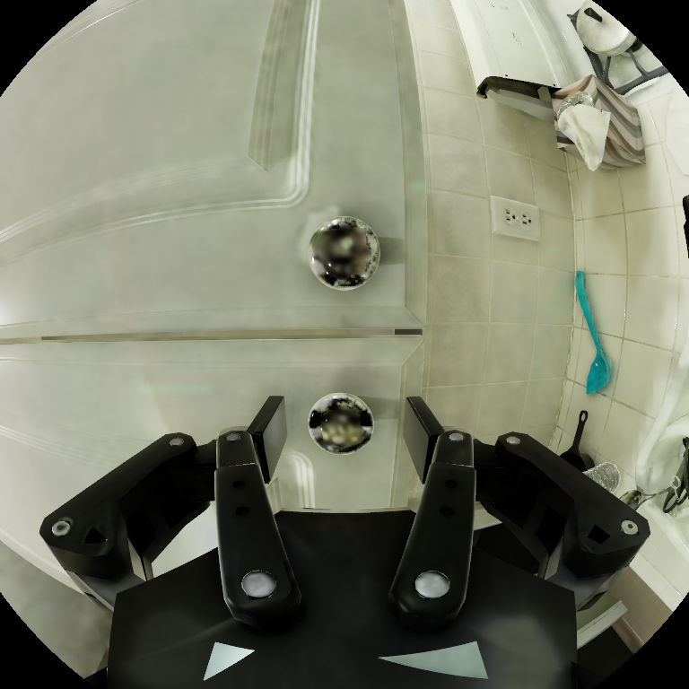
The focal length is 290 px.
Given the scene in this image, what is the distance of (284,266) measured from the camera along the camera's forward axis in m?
0.130

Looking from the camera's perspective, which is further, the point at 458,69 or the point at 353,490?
the point at 458,69

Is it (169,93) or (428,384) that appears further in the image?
(428,384)

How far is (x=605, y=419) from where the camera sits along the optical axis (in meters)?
0.377

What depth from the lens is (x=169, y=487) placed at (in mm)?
79

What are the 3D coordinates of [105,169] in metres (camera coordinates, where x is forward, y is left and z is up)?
(0.108, 0.139, 0.102)

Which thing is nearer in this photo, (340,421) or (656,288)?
(340,421)

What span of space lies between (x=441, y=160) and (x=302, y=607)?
1.758 ft

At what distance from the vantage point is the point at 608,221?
0.343 metres

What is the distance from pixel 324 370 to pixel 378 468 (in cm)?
6.5

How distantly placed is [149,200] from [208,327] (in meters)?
0.080

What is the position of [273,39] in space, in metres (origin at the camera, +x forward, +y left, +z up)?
(0.102, 0.043, 0.182)

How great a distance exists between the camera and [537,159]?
0.408m

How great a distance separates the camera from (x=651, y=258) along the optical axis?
0.264m

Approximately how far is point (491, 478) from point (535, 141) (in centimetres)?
65.1

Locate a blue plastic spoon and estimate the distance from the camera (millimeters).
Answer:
(594, 381), 409 millimeters

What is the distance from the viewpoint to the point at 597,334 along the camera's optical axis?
406mm

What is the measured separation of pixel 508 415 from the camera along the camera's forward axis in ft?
1.646
